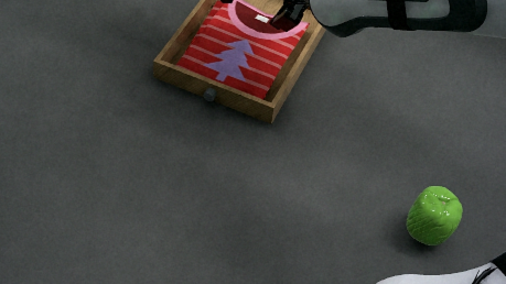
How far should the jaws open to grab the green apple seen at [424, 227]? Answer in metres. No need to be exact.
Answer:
0.07 m
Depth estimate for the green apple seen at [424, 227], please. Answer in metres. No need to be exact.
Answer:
1.07 m
